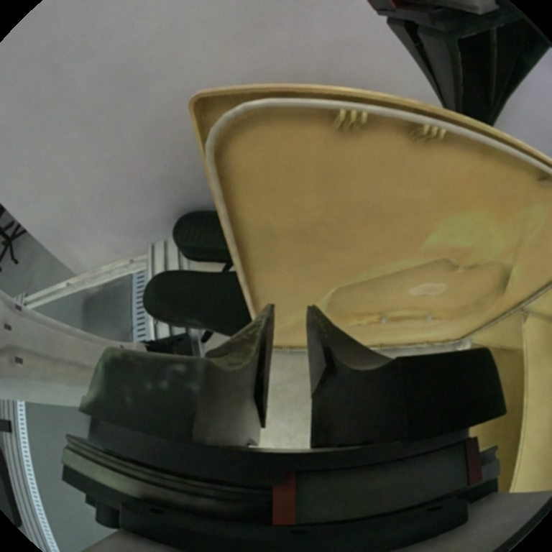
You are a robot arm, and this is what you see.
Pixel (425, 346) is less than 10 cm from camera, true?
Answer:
No.
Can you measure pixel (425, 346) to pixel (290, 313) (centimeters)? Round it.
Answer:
Roughly 27 cm in a straight line.
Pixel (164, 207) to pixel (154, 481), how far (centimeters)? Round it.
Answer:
Roughly 47 cm in a straight line.
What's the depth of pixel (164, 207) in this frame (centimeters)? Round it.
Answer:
42 cm, roughly.
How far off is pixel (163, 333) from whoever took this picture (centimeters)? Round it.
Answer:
Its depth is about 39 cm.
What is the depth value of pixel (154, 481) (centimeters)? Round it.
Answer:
It's about 3 cm away.
